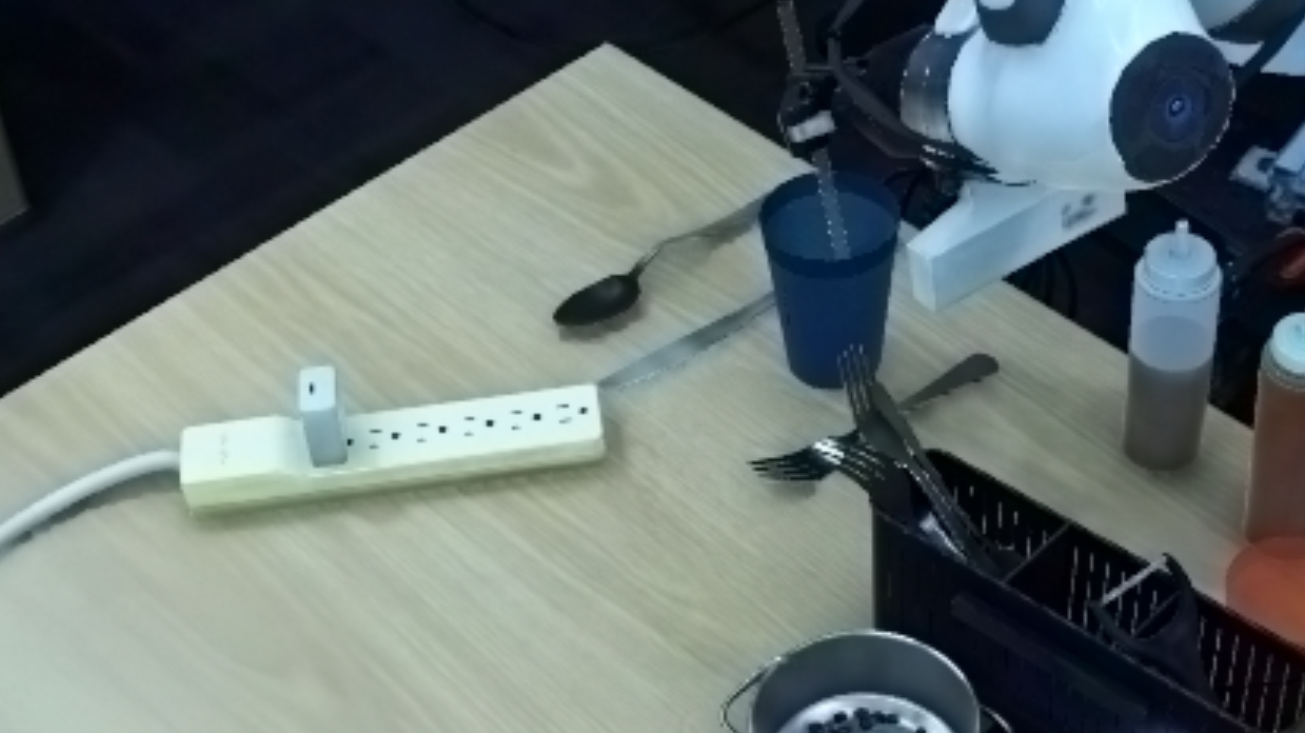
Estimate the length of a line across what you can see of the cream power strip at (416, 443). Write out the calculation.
True size ≈ 25.3 cm
Edges: (180, 475), (600, 419)
Size in the image = √((600 - 180)² + (475 - 419)²) = 424 px
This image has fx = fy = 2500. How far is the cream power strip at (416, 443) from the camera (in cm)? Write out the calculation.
Depth = focal length · true size / size in the image = 2500 · 25.3 / 424 = 149.2 cm
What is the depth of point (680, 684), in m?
1.390
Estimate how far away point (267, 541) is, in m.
1.494
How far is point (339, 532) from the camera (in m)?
1.495
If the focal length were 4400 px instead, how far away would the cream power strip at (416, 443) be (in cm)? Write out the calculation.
Depth = focal length · true size / size in the image = 4400 · 25.3 / 424 = 262.5 cm
